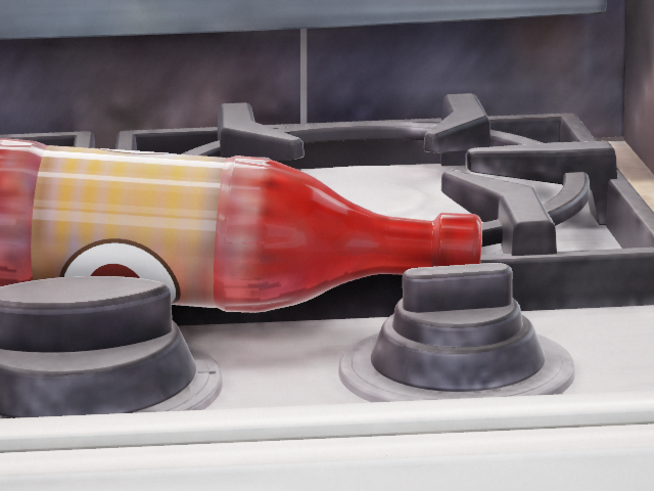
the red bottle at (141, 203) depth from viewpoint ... 40.8 centimeters.
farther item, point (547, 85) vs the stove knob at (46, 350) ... Point (547, 85).
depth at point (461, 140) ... 52.7 centimeters.
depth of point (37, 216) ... 40.7 centimeters.
